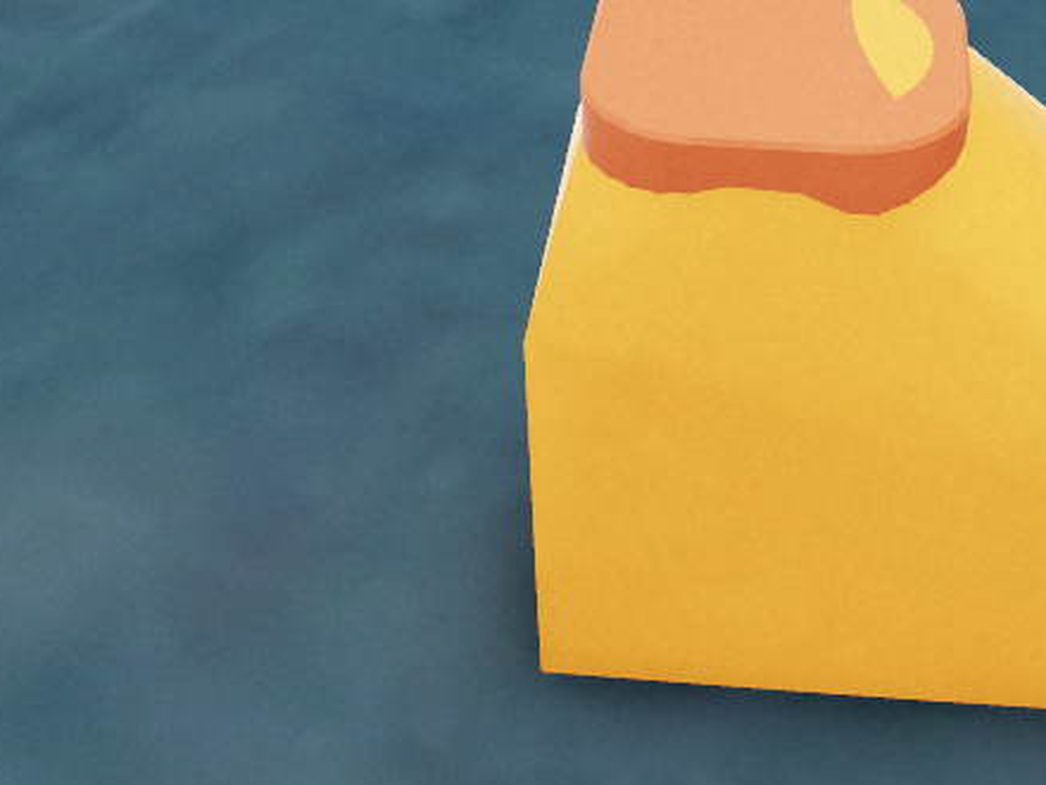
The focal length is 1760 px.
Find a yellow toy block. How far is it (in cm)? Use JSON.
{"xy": [849, 398], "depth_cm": 12.4}
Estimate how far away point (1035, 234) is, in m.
0.123
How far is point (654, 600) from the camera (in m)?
0.138
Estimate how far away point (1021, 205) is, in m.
0.124
